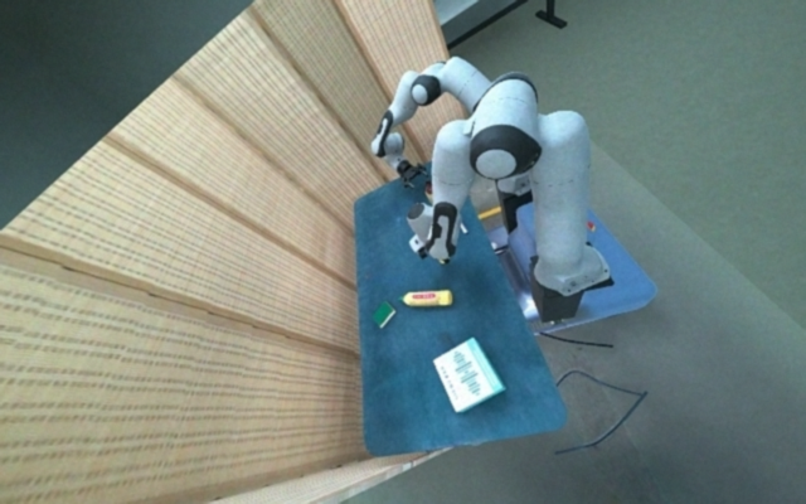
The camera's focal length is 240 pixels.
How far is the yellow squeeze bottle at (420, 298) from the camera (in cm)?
105.3
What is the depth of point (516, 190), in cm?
113.1
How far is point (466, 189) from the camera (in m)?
0.60
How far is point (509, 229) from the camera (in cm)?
137.6
